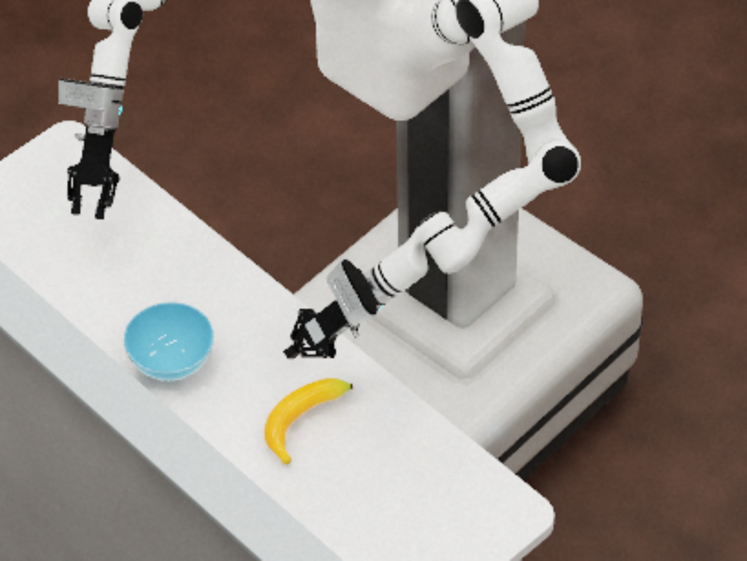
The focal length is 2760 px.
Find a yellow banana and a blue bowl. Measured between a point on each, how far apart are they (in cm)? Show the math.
Yellow banana: pixel (274, 424), depth ≈ 438.7 cm
Blue bowl: pixel (152, 337), depth ≈ 455.0 cm
Gap across the image ≈ 23.2 cm
Depth gap = 455.0 - 438.7 = 16.3 cm
Straight-line distance = √(gap across the image² + depth gap²) = √(23.2² + 16.3²) = 28.4 cm
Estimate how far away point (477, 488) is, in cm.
432.1
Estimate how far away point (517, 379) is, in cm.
502.6
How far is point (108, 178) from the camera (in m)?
4.531
